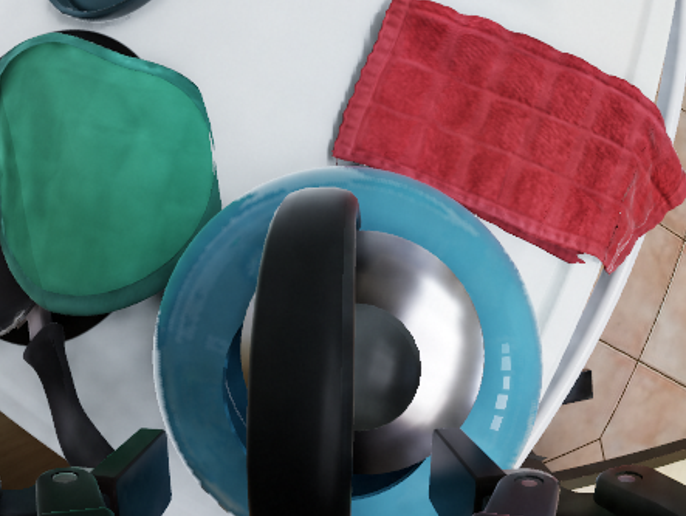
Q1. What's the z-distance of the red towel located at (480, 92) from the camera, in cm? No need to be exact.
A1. Looks like 30 centimetres.

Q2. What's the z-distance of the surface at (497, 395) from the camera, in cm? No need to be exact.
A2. Looks like 19 centimetres.

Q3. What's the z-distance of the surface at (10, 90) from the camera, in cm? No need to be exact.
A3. Looks like 27 centimetres.

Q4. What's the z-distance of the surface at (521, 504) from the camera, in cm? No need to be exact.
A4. Looks like 7 centimetres.

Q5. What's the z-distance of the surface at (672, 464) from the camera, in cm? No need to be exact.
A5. Looks like 45 centimetres.

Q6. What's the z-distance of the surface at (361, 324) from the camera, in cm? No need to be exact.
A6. Looks like 15 centimetres.

